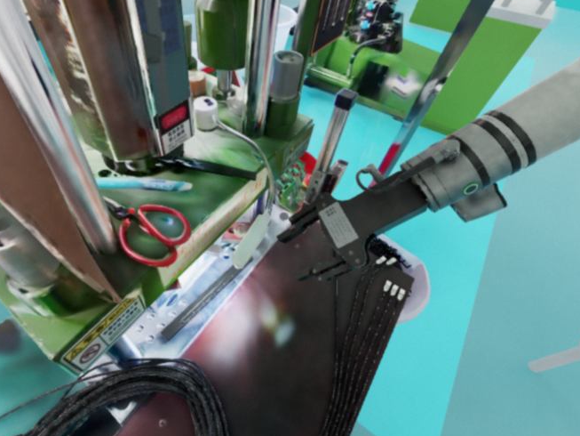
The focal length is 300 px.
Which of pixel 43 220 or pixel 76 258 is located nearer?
pixel 43 220

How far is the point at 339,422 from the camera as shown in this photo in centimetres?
44.3

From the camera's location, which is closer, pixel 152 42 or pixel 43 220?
pixel 43 220

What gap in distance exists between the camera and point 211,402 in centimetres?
40.0

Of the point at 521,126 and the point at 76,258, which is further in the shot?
the point at 521,126

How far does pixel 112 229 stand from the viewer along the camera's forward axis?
254 mm

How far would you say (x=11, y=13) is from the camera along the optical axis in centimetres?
11.7

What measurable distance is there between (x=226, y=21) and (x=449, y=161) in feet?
0.988

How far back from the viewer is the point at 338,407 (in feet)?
1.493

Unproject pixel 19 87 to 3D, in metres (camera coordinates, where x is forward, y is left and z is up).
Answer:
(0.135, 0.147, 0.071)

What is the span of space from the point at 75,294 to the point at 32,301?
3.3cm

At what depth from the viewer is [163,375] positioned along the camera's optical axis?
36.8 cm

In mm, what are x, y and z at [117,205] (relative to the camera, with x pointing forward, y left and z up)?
(294, 189, 13)

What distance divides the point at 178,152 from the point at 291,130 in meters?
0.175

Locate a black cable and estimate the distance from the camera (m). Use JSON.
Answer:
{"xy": [399, 296], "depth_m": 0.594}

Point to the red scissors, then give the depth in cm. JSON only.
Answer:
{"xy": [118, 213], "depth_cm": 29.4}

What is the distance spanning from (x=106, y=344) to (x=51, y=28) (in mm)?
288

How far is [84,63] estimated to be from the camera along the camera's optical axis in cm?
22.2

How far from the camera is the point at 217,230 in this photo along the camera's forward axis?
0.361 meters
